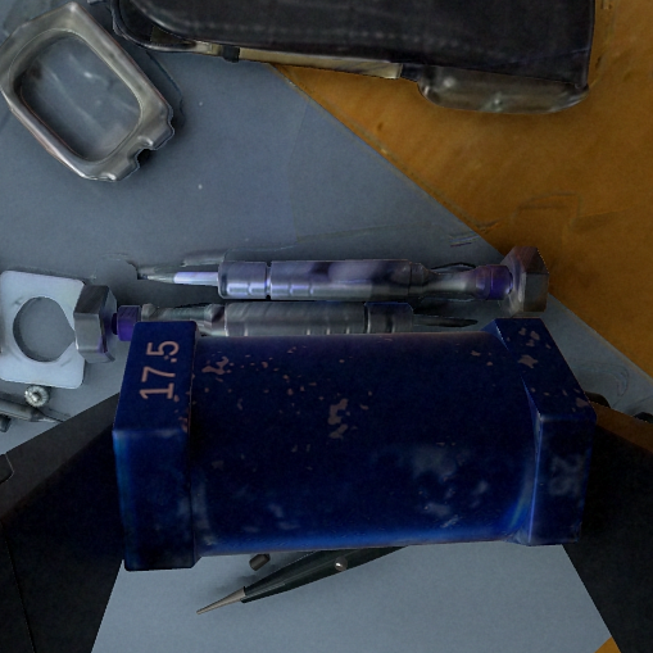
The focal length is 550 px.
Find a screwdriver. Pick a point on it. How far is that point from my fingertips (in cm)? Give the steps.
Where the fingertips would meet: at (323, 408), depth ≈ 11.2 cm
Screwdriver: at (521, 291), depth ≈ 14.3 cm
Ahead = object depth − fingertip depth = 14.3 − 11.2 = 3.1 cm
Right of the fingertips ≈ 5.3 cm
Down from the fingertips ≈ -2.6 cm
Total distance = √(ahead² + right² + down²) = √(3.1² + 5.3² + (-2.6)²) = 6.7 cm
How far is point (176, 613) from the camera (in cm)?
18.2
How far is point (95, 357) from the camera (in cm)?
14.3
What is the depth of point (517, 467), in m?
0.083
